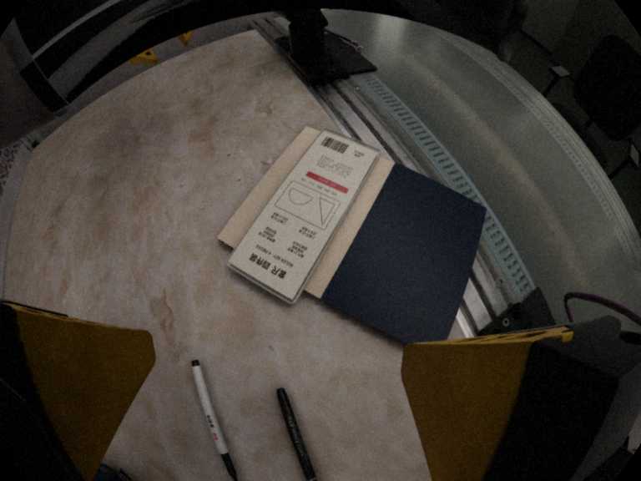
Quick one: depth of the dark blue book seen at (420, 224)? A rough figure will do.
26 centimeters
Quick one: depth of the point at (136, 138)? A rough figure will do.
34 centimeters
Quick one: depth of the white packet seen at (281, 267)? A rough figure will do.
24 centimeters
